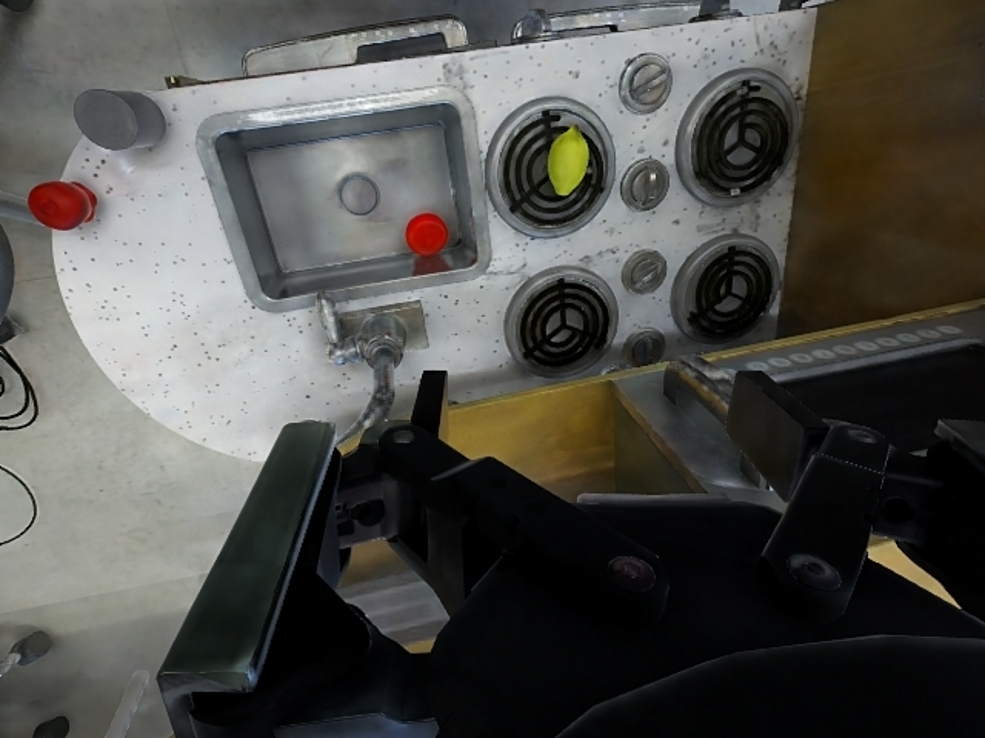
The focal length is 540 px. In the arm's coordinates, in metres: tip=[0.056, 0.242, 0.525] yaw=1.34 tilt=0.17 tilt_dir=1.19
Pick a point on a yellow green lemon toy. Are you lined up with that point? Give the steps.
Yellow green lemon toy: at (573, 156)
Going straight down, the gripper lands at: (439, 189)
Gap right in the picture ≈ 0.114 m
Gap up in the picture ≈ 0.041 m
Picture right, in the arm's axes = (cos(yaw), sin(yaw)) = (cos(1.34), sin(1.34)) = (0.229, 0.973)
Picture up, in the arm's axes = (-sin(yaw), cos(yaw)) = (-0.973, 0.229)
Move = gap right × picture right + gap up × picture up = 0.114 × (0.229, 0.973) + 0.041 × (-0.973, 0.229) = (-0.014, 0.120) m
New position = tip + move = (0.056, 0.242) + (-0.014, 0.120) = (0.042, 0.362) m
Length of the move = √((-0.014)² + 0.120²) = 0.121 m
Lined up (within 0.02 m)? 0.121 ≥ 0.02, so no
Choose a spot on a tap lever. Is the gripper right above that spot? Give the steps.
Tap lever: at (328, 319)
Going straight down, the gripper lands at: (439, 189)
Gap right in the picture ≈ -0.124 m
Gap up in the picture ≈ -0.108 m
Picture right, in the arm's axes = (cos(yaw), sin(yaw)) = (cos(1.34), sin(1.34)) = (0.229, 0.973)
Picture up, in the arm's axes = (-sin(yaw), cos(yaw)) = (-0.973, 0.229)
Move = gap right × picture right + gap up × picture up = -0.124 × (0.229, 0.973) + (-0.108) × (-0.973, 0.229) = (0.077, -0.145) m
New position = tip + move = (0.056, 0.242) + (0.077, -0.145) = (0.133, 0.097) m
Length of the move = √(0.077² + (-0.145)²) = 0.164 m
Lined up (within 0.02 m)? 0.164 ≥ 0.02, so no
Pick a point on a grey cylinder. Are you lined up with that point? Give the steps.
Grey cylinder: at (143, 117)
Going straight down, the gripper lands at: (439, 189)
Gap right in the picture ≈ -0.242 m
Gap up in the picture ≈ 0.072 m
Picture right, in the arm's axes = (cos(yaw), sin(yaw)) = (cos(1.34), sin(1.34)) = (0.229, 0.973)
Picture up, in the arm's axes = (-sin(yaw), cos(yaw)) = (-0.973, 0.229)
Move = gap right × picture right + gap up × picture up = -0.242 × (0.229, 0.973) + 0.072 × (-0.973, 0.229) = (-0.125, -0.219) m
New position = tip + move = (0.056, 0.242) + (-0.125, -0.219) = (-0.069, 0.023) m
Length of the move = √((-0.125)² + (-0.219)²) = 0.252 m
Lined up (within 0.02 m)? 0.252 ≥ 0.02, so no
